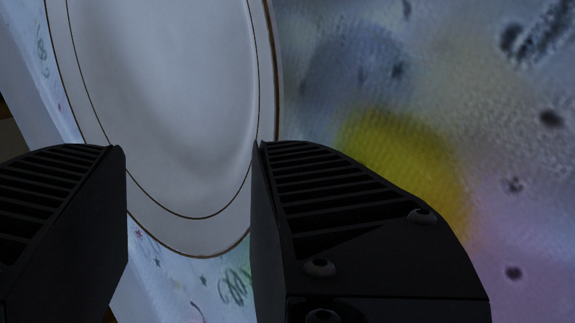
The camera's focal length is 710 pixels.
(1) fingertips to the spot at pixel (154, 11) under 2.1 inches? (yes/no)
Solution: no
(2) How far does the hand need to go straight ahead to be even with the spot at pixel (213, 131)?
Solution: around 4 inches
(3) how far to the spot at pixel (204, 96) from the fingertips
Solution: around 4 inches
